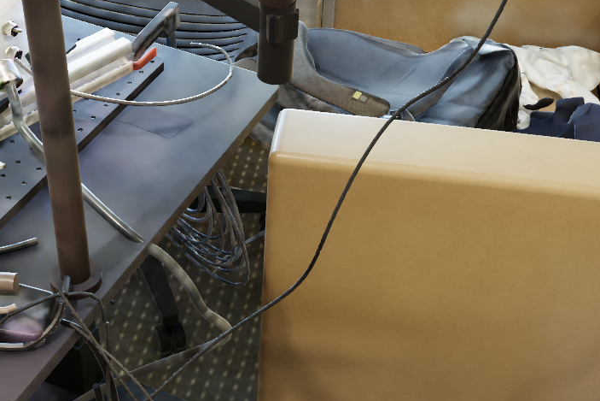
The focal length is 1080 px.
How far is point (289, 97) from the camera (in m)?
1.66
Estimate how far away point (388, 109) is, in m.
1.55
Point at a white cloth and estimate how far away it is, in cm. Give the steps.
Pixel: (588, 65)
Edges: (576, 46), (598, 84)
Span in the image = √((598 − 576)² + (84 − 46)²) = 44 px
True span ≈ 7.7 cm
Depth = focal length × true span / span in the image = 1080 × 7.7 / 44 = 189.0 cm
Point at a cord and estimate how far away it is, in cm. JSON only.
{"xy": [101, 350], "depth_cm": 97.1}
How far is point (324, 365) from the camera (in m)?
1.47
